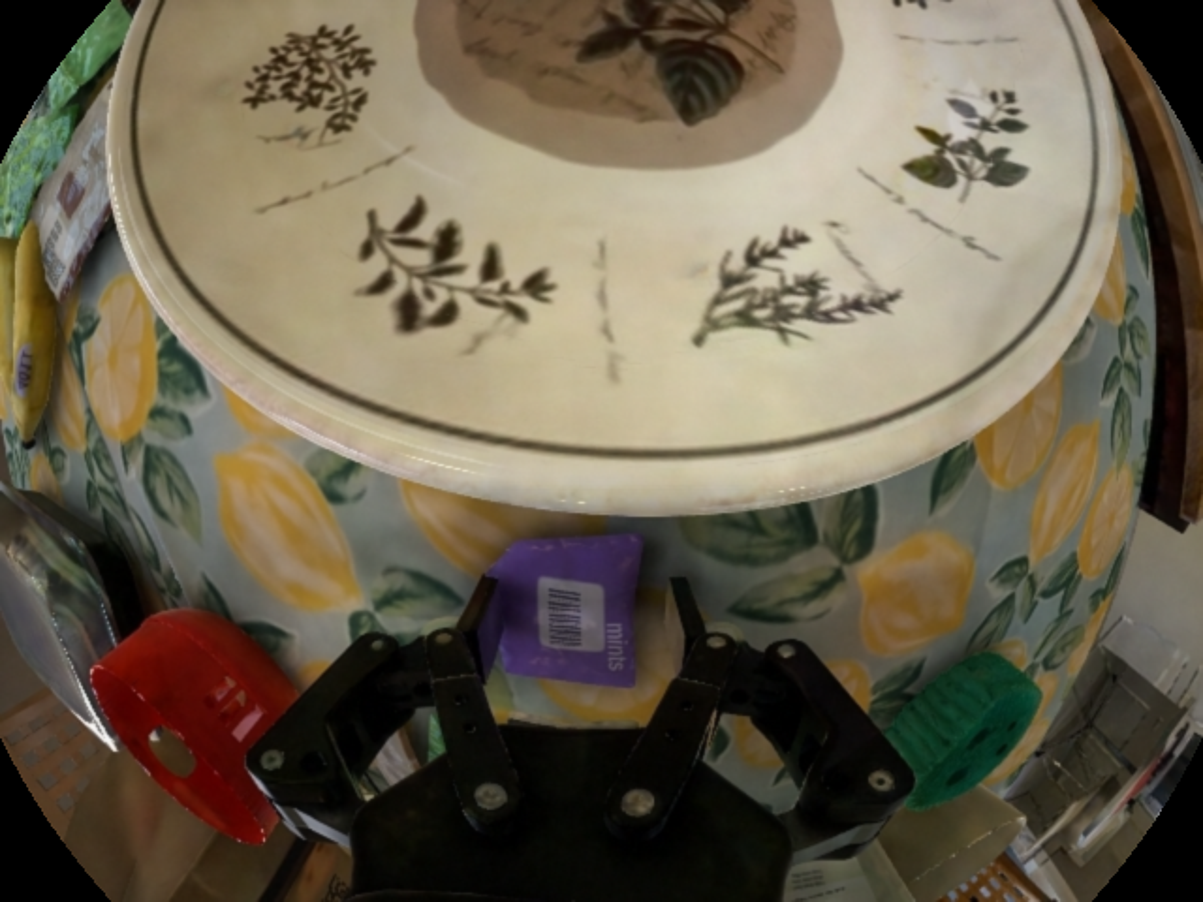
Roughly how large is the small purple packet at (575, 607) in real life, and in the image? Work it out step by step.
Actual size: about 4.7 cm
Edges: (502, 602), (633, 611)
Size in the image = sqrt((633 - 502)^2 + (611 - 602)^2) = 131 px
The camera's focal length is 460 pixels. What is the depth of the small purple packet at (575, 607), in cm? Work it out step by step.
Depth = focal length * actual size / size in the image = 460 * 4.7 / 131 = 16.5 cm
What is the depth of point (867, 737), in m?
0.073
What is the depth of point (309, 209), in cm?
9.7
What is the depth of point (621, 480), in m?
0.075
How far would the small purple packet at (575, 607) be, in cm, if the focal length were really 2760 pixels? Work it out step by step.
Depth = focal length * actual size / size in the image = 2760 * 4.7 / 131 = 99.0 cm
